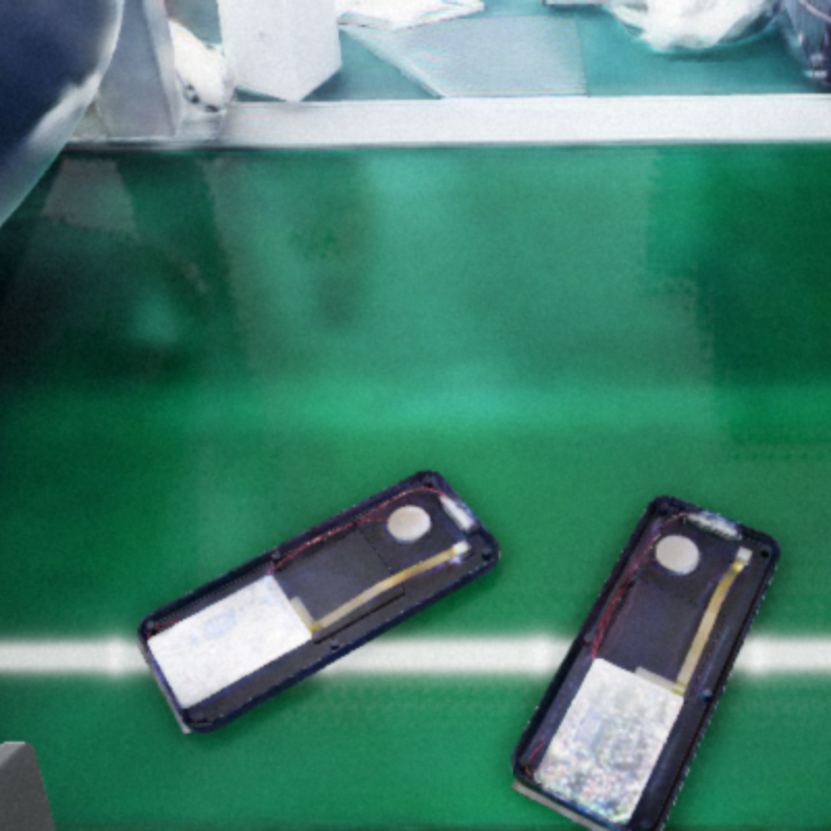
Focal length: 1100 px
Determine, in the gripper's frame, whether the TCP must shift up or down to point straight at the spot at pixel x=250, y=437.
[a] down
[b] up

a

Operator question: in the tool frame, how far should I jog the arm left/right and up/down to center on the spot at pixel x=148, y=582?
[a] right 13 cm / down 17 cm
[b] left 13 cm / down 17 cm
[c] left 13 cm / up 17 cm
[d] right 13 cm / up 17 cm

b

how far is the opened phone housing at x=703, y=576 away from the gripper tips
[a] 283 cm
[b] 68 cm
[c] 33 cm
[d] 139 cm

c

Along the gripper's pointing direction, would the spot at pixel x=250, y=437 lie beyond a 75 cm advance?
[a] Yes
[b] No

b

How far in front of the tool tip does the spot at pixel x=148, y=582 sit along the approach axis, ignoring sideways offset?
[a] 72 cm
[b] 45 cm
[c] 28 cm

c

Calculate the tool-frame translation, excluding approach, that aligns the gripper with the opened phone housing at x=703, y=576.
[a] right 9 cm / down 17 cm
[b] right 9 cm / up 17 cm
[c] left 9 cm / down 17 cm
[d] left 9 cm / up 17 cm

a

